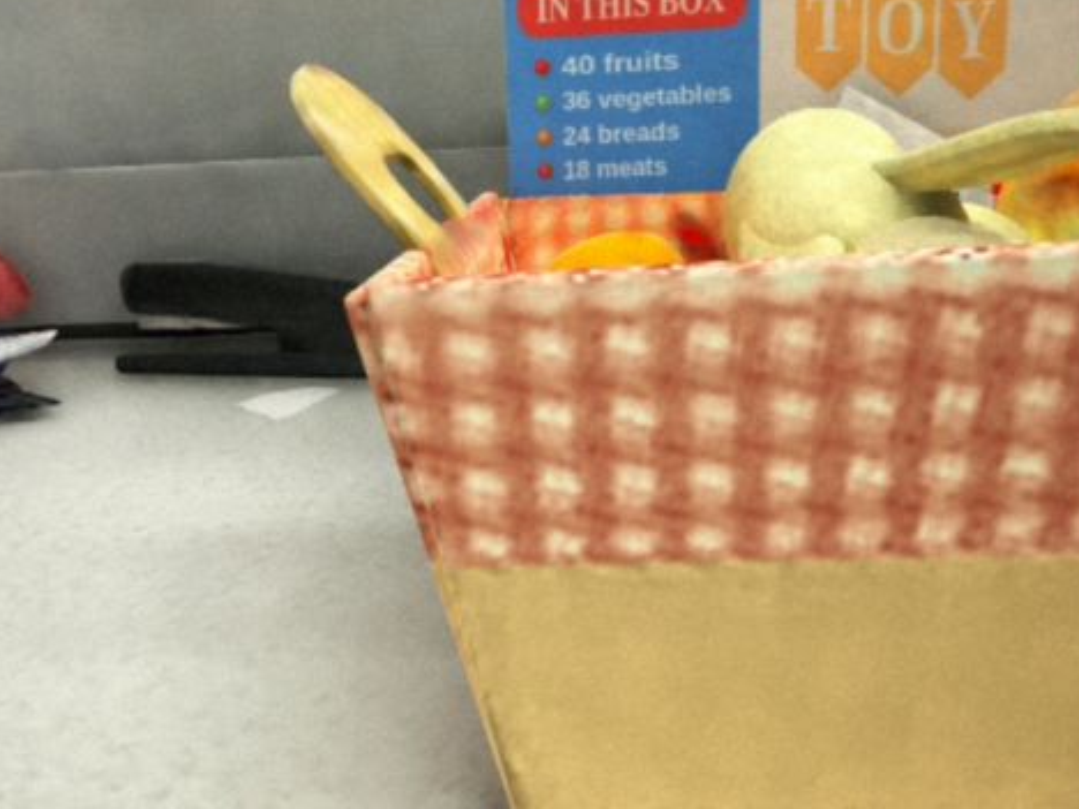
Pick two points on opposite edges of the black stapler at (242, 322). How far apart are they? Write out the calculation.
Real size ≈ 5.5 cm
Opposite edges: (241, 375), (244, 263)
Apparent size = sqrt((244 - 241)^2 + (375 - 263)^2) = 112 px
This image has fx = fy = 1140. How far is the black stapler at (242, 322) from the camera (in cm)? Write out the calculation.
Depth = focal length * real size / apparent size = 1140 * 5.5 / 112 = 56.0 cm
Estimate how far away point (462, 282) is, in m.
0.15
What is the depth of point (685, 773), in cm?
18.3
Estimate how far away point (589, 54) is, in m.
0.32
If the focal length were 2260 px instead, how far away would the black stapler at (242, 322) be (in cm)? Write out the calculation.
Depth = focal length * real size / apparent size = 2260 * 5.5 / 112 = 111.0 cm
